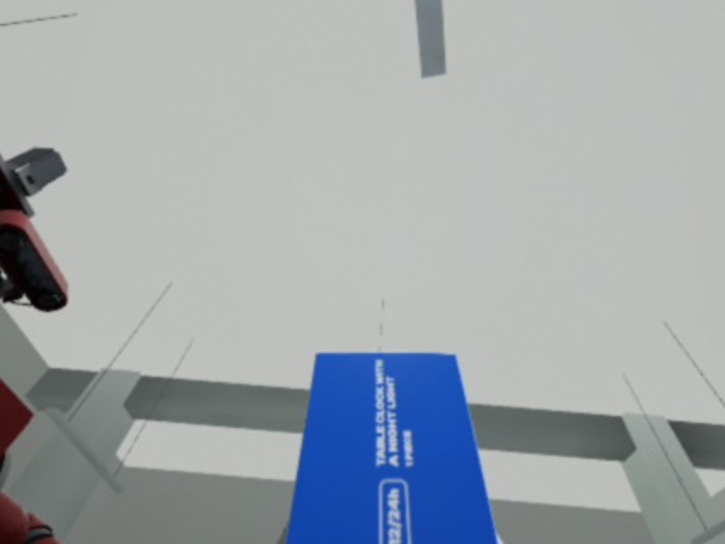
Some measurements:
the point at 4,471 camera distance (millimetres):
525
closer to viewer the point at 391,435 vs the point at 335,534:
point at 335,534
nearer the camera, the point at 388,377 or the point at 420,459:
point at 420,459
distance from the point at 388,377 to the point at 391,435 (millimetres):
30
